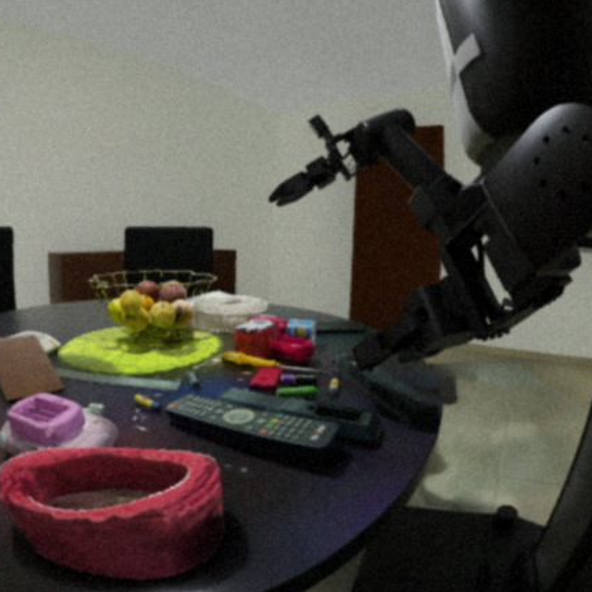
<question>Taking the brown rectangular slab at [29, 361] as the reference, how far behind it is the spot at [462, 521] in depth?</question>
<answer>20.0 centimeters</answer>
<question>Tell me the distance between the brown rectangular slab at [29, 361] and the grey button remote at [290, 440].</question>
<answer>42.4 centimeters</answer>
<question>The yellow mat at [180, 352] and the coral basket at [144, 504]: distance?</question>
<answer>43.2 centimeters</answer>
